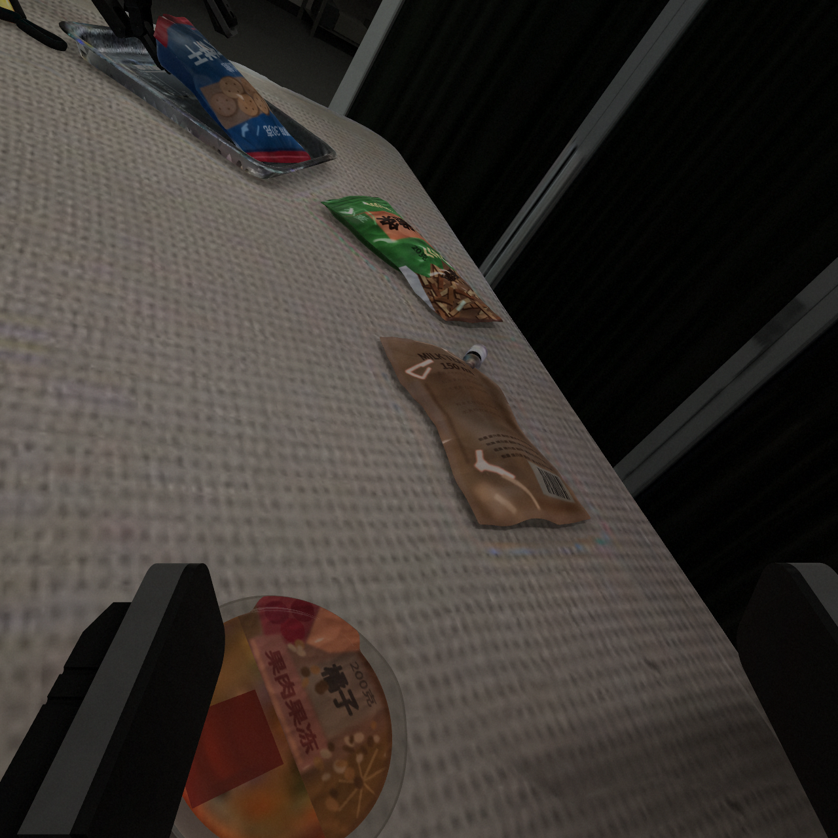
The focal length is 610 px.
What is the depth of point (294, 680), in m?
0.205
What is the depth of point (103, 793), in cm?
6.1
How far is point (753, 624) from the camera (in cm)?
9.5
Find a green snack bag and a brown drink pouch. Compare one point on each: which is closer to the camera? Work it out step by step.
Green snack bag: at (388, 240), depth ≈ 60.2 cm
Brown drink pouch: at (525, 484), depth ≈ 41.2 cm
Comparison: 41.2 < 60.2
Closer: brown drink pouch
